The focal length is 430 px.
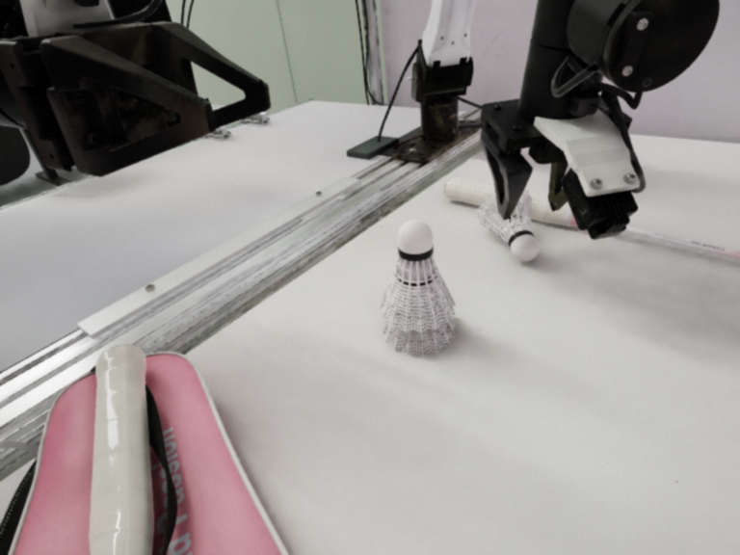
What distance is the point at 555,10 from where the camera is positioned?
0.939 ft

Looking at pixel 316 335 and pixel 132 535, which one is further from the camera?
pixel 316 335

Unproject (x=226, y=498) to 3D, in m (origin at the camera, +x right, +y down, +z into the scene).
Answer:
(-0.077, 0.119, 0.234)

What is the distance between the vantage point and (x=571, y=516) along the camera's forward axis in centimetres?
23.6

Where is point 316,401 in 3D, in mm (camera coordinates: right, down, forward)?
(-40, 92, 322)

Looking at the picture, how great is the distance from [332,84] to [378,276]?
53.36 inches

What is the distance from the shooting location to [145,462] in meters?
0.24

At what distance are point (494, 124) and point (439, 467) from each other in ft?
0.86

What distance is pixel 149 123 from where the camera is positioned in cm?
27.2

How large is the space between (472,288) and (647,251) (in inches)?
7.25

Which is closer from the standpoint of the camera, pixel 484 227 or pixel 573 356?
pixel 573 356

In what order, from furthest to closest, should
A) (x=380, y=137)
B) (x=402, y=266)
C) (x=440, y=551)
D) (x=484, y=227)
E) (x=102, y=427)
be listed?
(x=380, y=137) → (x=484, y=227) → (x=402, y=266) → (x=102, y=427) → (x=440, y=551)

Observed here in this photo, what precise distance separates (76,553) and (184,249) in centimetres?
36.0

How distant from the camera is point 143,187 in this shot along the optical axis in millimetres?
725

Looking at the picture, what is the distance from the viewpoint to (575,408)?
293 millimetres

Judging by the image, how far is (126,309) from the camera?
0.42 meters

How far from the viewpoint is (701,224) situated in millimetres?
466
